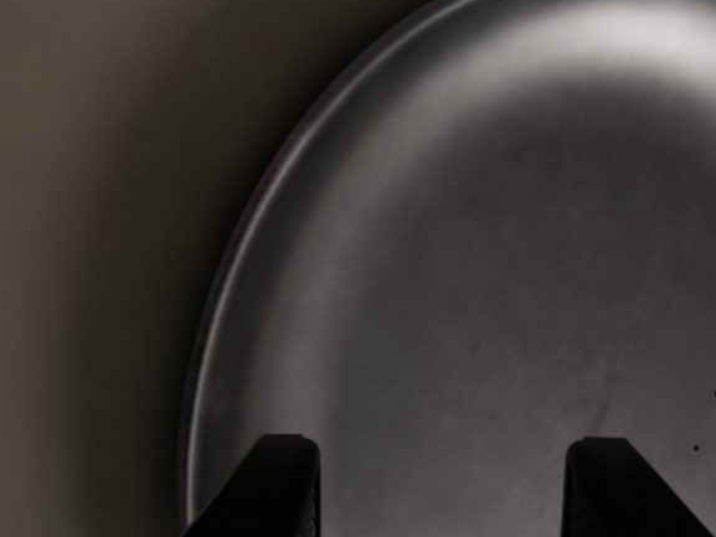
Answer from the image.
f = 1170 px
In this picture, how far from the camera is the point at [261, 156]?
21.8cm

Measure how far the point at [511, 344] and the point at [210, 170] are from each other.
7.5cm

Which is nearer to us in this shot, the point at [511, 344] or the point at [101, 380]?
the point at [101, 380]

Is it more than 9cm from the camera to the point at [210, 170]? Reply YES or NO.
YES

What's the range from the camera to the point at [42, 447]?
20.3cm

